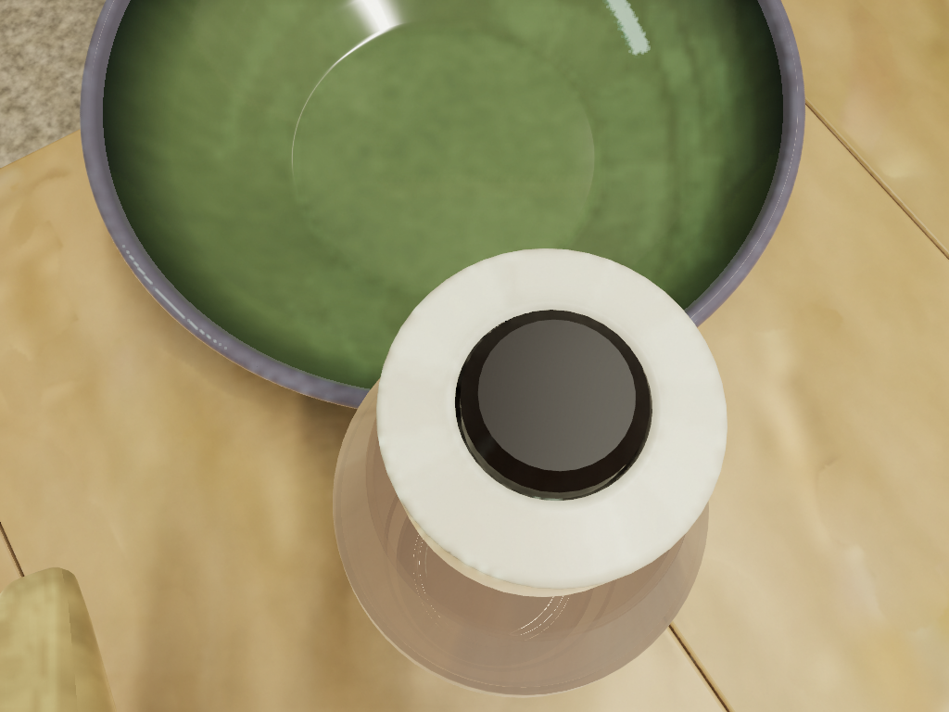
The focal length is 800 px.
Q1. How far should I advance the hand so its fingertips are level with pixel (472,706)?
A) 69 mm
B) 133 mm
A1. A) 69 mm

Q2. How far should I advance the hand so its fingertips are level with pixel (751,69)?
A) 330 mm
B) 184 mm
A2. B) 184 mm

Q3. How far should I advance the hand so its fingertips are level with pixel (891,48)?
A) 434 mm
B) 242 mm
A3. B) 242 mm

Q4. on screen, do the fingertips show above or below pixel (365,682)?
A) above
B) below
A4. A) above

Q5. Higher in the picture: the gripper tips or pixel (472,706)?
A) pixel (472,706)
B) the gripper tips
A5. B) the gripper tips

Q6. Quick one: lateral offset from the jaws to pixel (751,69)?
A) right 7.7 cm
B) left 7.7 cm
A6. A) right 7.7 cm

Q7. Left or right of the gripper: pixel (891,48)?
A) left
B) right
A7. B) right

